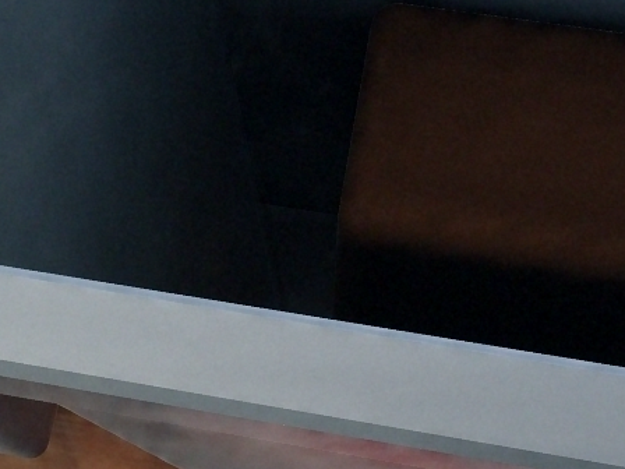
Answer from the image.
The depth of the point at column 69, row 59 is 6.6 cm.
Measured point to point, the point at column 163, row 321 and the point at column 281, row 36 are 5.0 cm apart.
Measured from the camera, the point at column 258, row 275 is 13.5 cm away.
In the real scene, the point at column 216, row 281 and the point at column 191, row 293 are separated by 0.7 cm, point to point.
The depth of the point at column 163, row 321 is 4.8 cm.
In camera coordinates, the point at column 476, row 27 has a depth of 8.4 cm.
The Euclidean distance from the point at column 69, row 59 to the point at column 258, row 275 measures 7.1 cm.
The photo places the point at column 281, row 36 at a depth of 9.4 cm.
